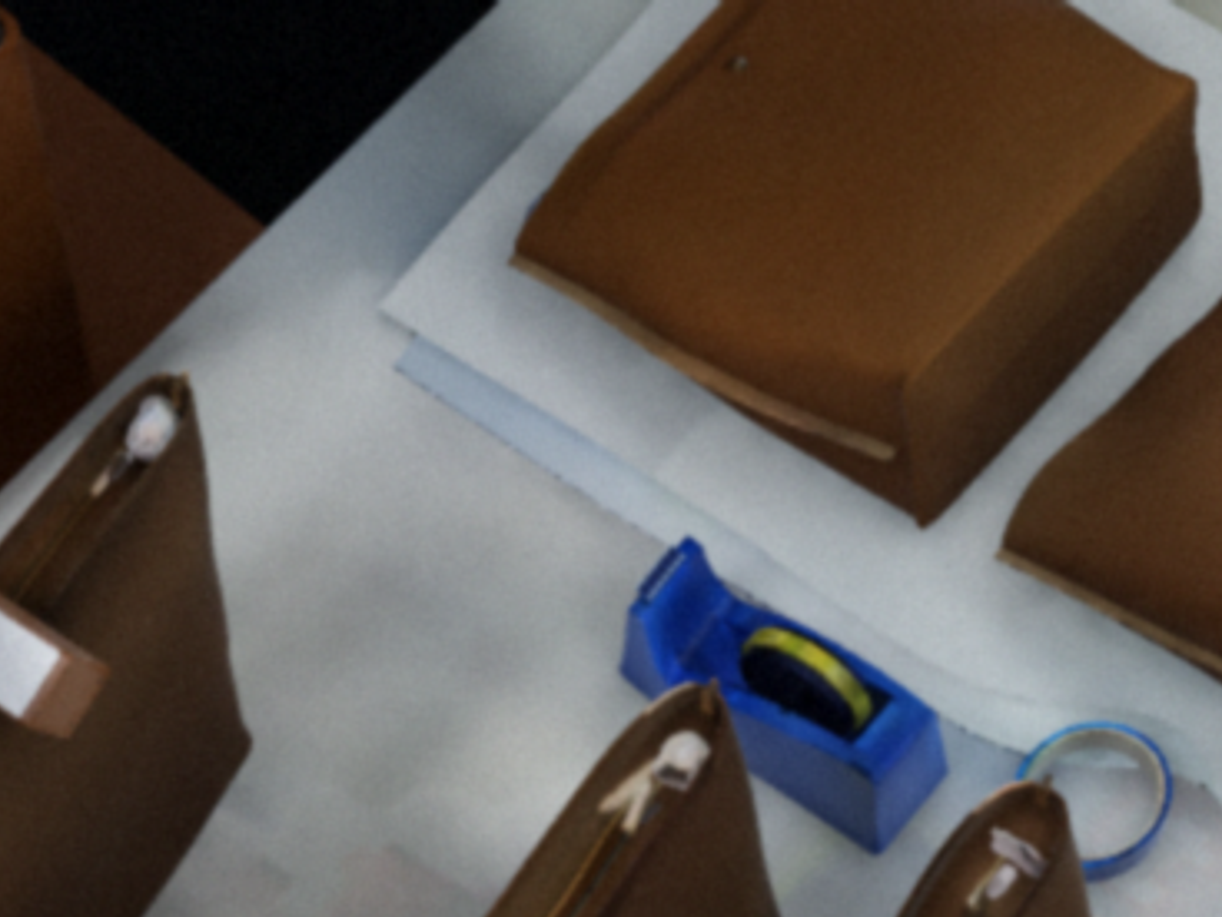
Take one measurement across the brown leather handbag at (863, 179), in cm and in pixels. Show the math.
Physical size ≈ 30.4 cm
Edges: (671, 54), (1103, 335)
Size in pixels = √((1103 - 671)² + (335 - 54)²) = 515 px
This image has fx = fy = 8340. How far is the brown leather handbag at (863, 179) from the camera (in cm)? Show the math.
Distance from the camera = focal length × physical size / size in pixels = 8340 × 30.4 / 515 = 492.3 cm
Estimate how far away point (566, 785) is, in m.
4.792
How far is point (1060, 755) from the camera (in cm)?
476.8
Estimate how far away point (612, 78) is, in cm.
496.9
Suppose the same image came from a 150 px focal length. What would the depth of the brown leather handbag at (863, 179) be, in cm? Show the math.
Distance from the camera = focal length × physical size / size in pixels = 150 × 30.4 / 515 = 8.9 cm
